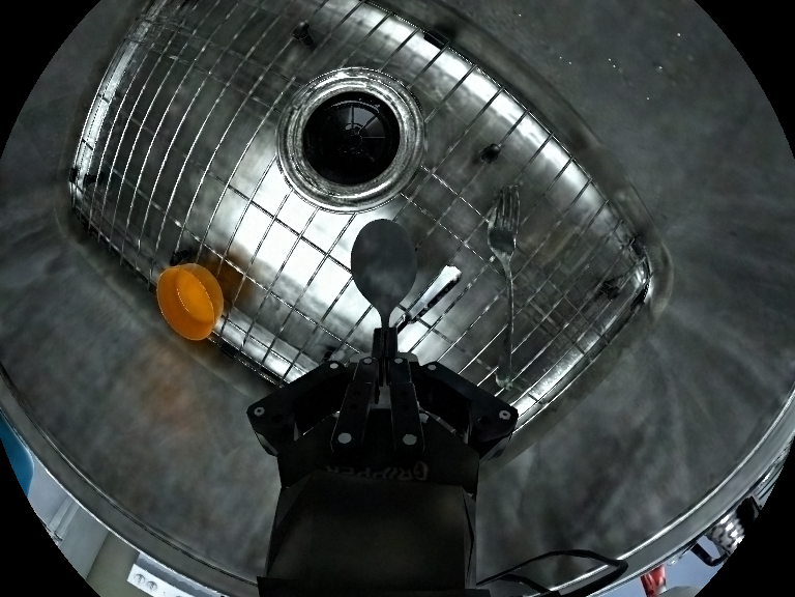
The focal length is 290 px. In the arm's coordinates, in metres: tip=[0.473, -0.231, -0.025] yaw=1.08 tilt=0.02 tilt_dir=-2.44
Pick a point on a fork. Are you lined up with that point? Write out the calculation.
Fork: pixel (498, 235)
Spot straight below the gripper: (390, 298)
Offset right in the picture ≈ 0.084 m
Offset up in the picture ≈ 0.068 m
Picture right, in the arm's axes = (cos(yaw), sin(yaw)) = (cos(1.08), sin(1.08)) = (0.471, 0.882)
Picture up, in the arm's axes = (-sin(yaw), cos(yaw)) = (-0.882, 0.471)
Move = offset right × picture right + offset up × picture up = 0.084 × (0.471, 0.882) + 0.068 × (-0.882, 0.471) = (-0.020, 0.106) m
New position = tip + move = (0.473, -0.231) + (-0.020, 0.106) = (0.453, -0.125) m
Distance to move = √((-0.020)² + 0.106²) = 0.108 m
Lined up (within 0.02 m)? 0.108 ≥ 0.02, so no
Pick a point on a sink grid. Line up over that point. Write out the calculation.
Sink grid: pixel (305, 38)
Spot straight below the gripper: (390, 298)
Offset right in the picture ≈ -0.070 m
Offset up in the picture ≈ 0.238 m
Picture right, in the arm's axes = (cos(yaw), sin(yaw)) = (cos(1.08), sin(1.08)) = (0.471, 0.882)
Picture up, in the arm's axes = (-sin(yaw), cos(yaw)) = (-0.882, 0.471)
Move = offset right × picture right + offset up × picture up = -0.070 × (0.471, 0.882) + 0.238 × (-0.882, 0.471) = (-0.243, 0.050) m
New position = tip + move = (0.473, -0.231) + (-0.243, 0.050) = (0.230, -0.181) m
Distance to move = √((-0.243)² + 0.050²) = 0.248 m
Already lined up (within 0.02 m)? 0.248 ≥ 0.02, so no
